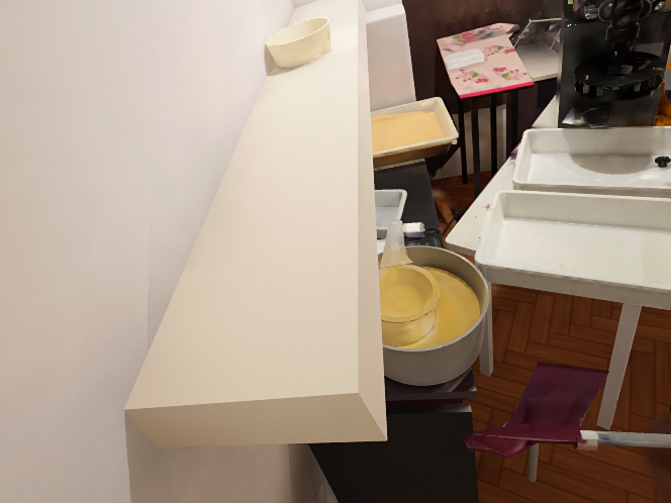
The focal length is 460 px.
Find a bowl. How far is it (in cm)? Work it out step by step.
Pixel: (284, 51)
Edge pixels: (271, 54), (330, 31)
Size in pixels = √((330 − 271)² + (54 − 31)²) = 63 px
Real size ≈ 17.2 cm
Depth = focal length × real size ÷ size in pixels = 460 × 17.2 ÷ 63 = 125.6 cm
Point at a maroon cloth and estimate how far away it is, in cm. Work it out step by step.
Pixel: (561, 408)
Edge pixels: (522, 394), (571, 444)
Size in pixels = √((571 − 522)² + (444 − 394)²) = 70 px
Real size ≈ 15.0 cm
Depth = focal length × real size ÷ size in pixels = 460 × 15.0 ÷ 70 = 98.6 cm
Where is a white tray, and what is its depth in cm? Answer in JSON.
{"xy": [556, 229], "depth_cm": 123.5}
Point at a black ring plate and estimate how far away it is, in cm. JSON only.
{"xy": [641, 59], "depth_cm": 125.9}
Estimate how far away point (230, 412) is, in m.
0.484
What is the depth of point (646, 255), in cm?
109.3
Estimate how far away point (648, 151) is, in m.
1.359
